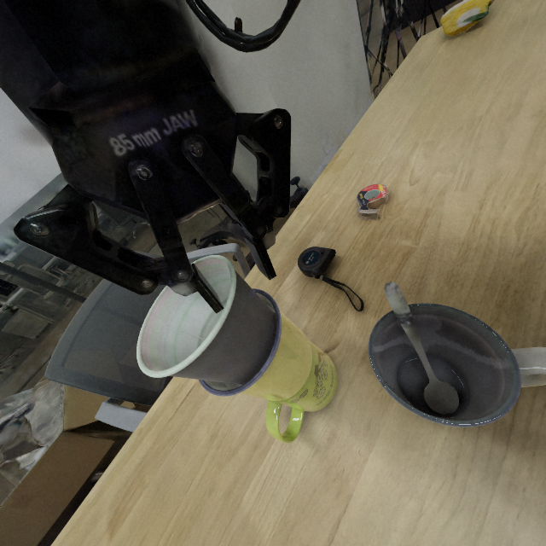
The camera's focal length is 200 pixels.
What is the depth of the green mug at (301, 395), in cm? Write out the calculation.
True size: about 11.5 cm
Opposite edges: (274, 438), (328, 356)
Size in the image = sqrt((328 - 274)^2 + (438 - 356)^2) = 98 px
Depth = focal length * true size / size in the image = 200 * 11.5 / 98 = 23.5 cm
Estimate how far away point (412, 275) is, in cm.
31.0
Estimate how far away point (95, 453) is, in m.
0.934
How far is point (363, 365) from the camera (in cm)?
27.7
